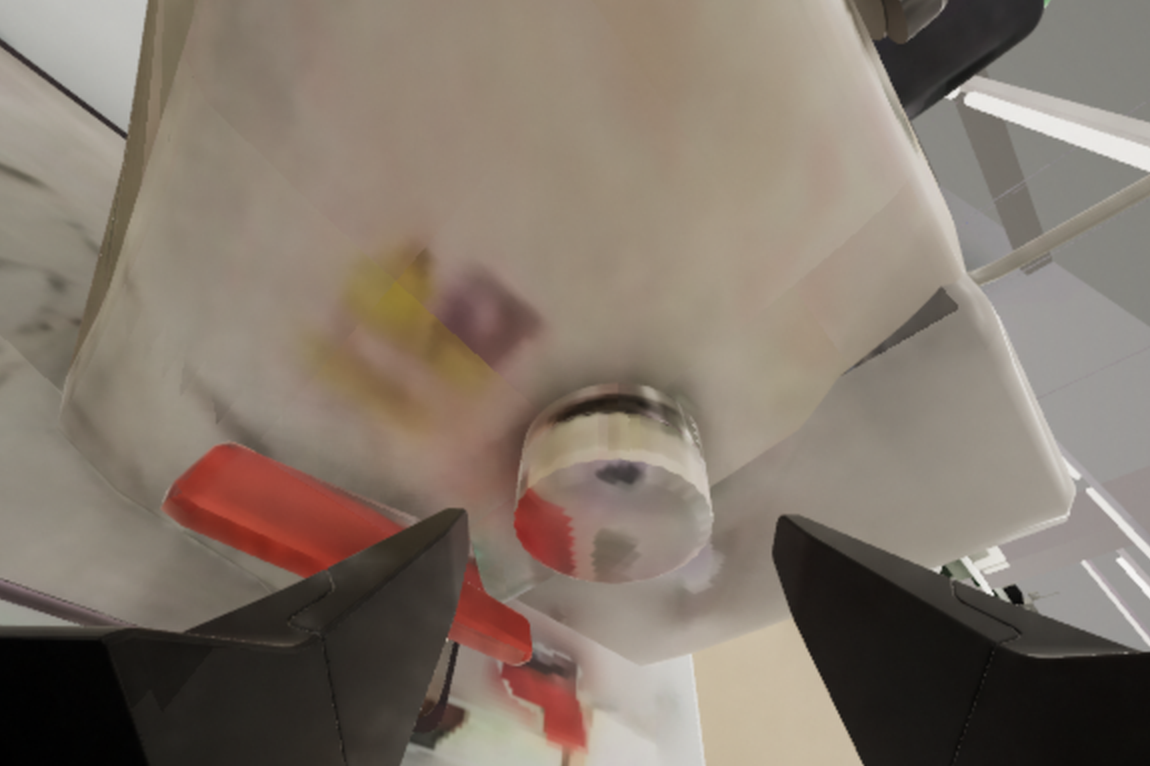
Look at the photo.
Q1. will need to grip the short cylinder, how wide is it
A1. About 4.2 centimeters, judging by the image.

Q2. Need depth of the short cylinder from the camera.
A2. 10.8 centimeters or so.

